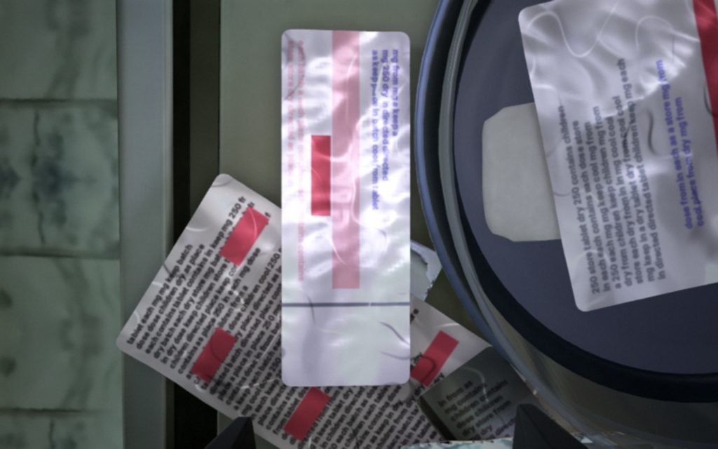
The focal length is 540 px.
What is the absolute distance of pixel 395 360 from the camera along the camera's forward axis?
0.177m

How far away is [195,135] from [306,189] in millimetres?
54

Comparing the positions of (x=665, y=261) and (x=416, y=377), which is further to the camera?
(x=416, y=377)

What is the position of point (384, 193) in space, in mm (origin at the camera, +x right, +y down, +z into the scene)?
(8, -10, 177)

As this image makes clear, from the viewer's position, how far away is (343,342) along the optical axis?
176 mm

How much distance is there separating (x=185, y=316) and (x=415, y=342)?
0.261 ft

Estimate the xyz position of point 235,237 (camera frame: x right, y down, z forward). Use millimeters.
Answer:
(-42, 4, 181)

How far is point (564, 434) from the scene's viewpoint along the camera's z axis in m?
0.090

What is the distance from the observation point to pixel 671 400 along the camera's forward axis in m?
0.184

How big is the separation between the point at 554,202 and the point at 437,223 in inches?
1.44

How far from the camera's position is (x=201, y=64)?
19.6 centimetres

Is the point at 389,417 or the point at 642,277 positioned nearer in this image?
the point at 642,277

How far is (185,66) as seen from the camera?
192 mm

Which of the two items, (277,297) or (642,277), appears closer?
(642,277)

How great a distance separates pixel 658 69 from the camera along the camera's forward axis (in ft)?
0.514

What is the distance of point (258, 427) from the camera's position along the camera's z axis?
0.189 meters

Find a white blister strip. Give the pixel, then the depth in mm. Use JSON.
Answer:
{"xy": [352, 336], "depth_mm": 176}

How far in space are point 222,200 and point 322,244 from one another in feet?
0.121
